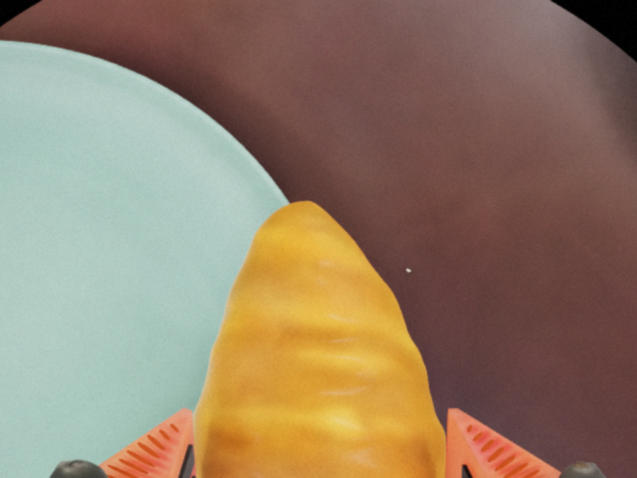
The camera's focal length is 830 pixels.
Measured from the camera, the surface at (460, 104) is 32.0 cm away.
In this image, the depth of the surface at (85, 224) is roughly 29.8 cm.
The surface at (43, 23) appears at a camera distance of 32.3 cm.
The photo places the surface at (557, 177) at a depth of 31.5 cm.
